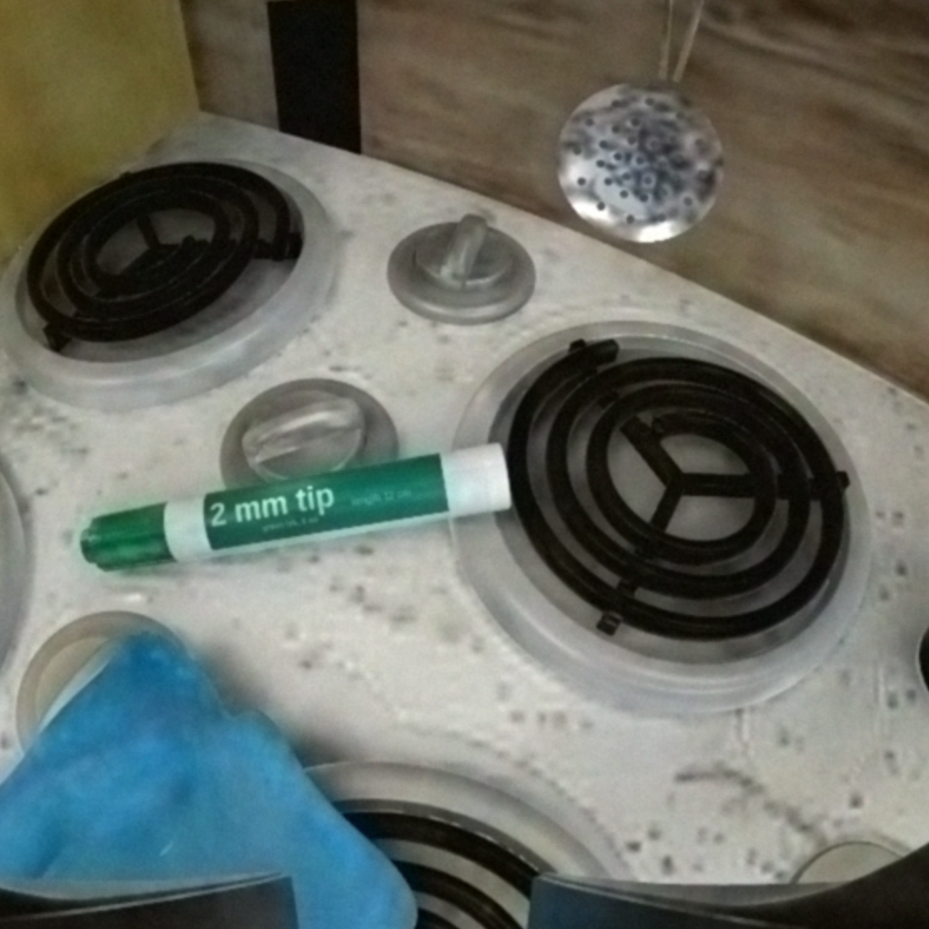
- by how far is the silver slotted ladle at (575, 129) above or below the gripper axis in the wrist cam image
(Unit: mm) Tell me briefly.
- I'd say 126 millimeters up.
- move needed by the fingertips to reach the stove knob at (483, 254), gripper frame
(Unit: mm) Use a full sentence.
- The move is 23 millimeters right, 89 millimeters up and 200 millimeters forward.
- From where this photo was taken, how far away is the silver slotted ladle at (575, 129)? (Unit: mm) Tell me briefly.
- The silver slotted ladle at (575, 129) sits about 197 millimeters away.
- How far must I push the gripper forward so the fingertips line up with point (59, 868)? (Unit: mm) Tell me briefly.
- 50 millimeters in the pointing direction.
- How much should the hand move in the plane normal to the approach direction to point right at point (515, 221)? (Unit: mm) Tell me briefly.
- I'd say 39 millimeters right and 104 millimeters up.
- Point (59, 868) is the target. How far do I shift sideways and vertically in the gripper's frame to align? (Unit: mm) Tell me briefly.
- Move the gripper 88 millimeters left and 52 millimeters down.
